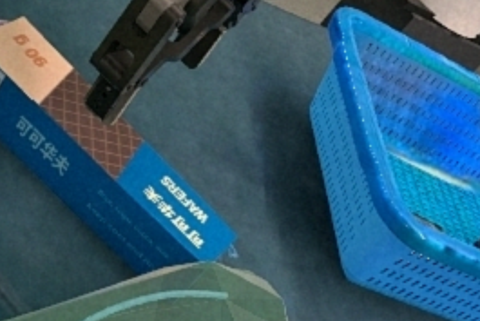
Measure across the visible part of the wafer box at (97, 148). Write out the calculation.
Physical size ≈ 6.5 cm
Edges: (54, 192), (125, 121)
Apparent size = √((125 - 54)² + (192 - 121)²) = 100 px
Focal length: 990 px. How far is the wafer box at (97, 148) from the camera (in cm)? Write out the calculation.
Distance = focal length × physical size / apparent size = 990 × 6.5 / 100 = 64.3 cm
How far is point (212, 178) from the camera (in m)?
0.734
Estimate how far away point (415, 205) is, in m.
0.880
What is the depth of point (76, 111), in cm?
62.3
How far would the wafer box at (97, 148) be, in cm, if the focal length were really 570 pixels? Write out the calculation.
Distance = focal length × physical size / apparent size = 570 × 6.5 / 100 = 37.0 cm
